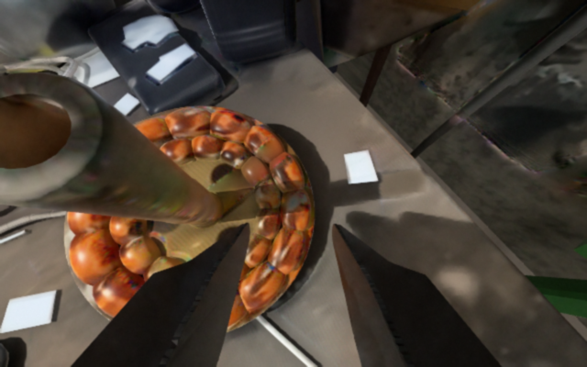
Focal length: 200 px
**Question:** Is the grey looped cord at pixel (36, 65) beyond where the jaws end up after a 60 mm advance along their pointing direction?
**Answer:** Yes.

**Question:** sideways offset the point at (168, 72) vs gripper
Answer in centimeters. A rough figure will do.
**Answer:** My estimate is 10 cm left.

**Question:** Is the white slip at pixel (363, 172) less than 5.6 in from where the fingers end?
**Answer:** Yes.

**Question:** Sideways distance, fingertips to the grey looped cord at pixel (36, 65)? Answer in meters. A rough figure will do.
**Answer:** Roughly 0.24 m left.

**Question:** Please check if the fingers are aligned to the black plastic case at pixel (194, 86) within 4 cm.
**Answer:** No.

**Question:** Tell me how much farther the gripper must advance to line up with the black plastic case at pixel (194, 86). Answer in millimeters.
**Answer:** Roughly 113 mm.

